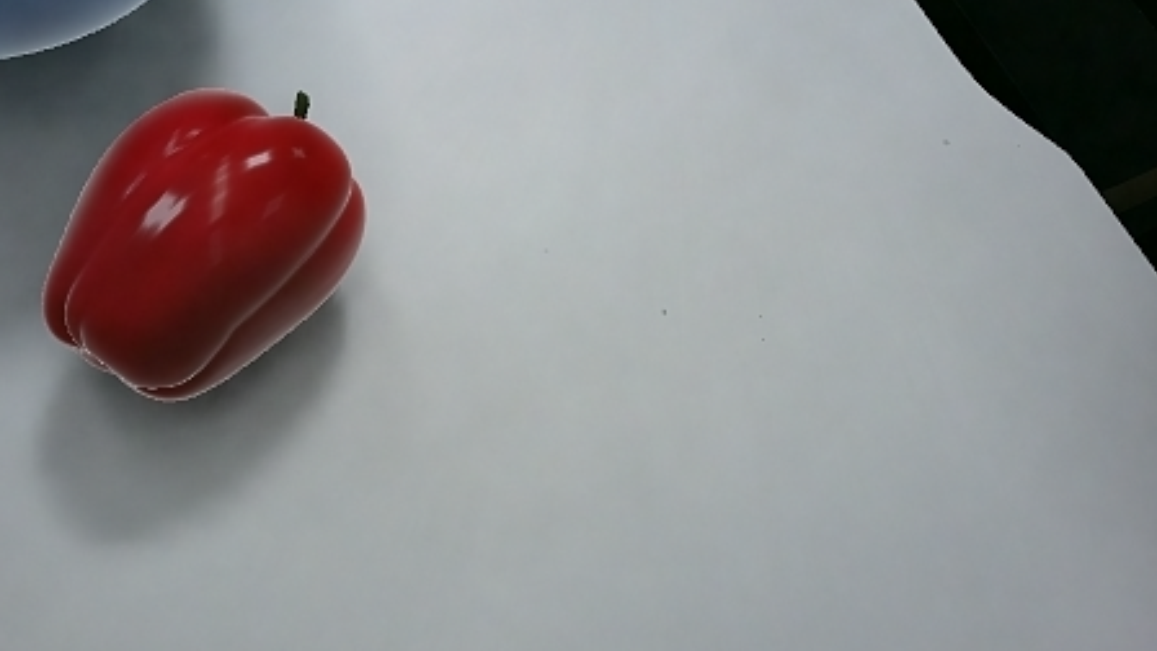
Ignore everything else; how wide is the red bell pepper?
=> Approximately 0.088 meters
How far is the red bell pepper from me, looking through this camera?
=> Approximately 0.237 meters
